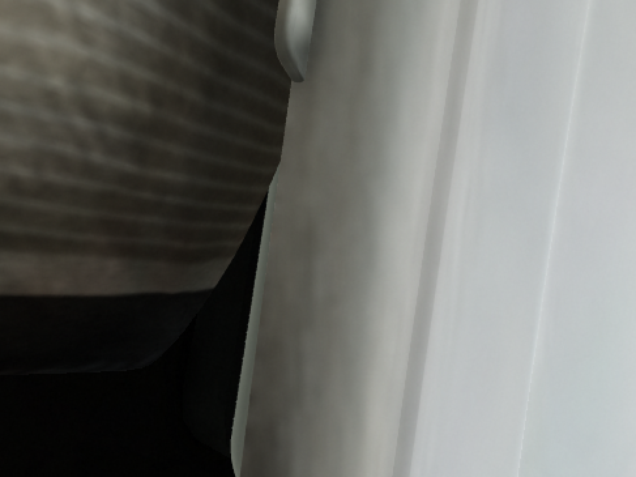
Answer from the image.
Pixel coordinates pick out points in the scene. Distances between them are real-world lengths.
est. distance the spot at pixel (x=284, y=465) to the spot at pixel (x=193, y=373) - 19.2 centimeters
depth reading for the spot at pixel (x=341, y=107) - 12.3 centimeters
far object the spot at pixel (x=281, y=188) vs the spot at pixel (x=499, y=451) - The spot at pixel (x=499, y=451)
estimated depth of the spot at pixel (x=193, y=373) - 31.4 centimeters
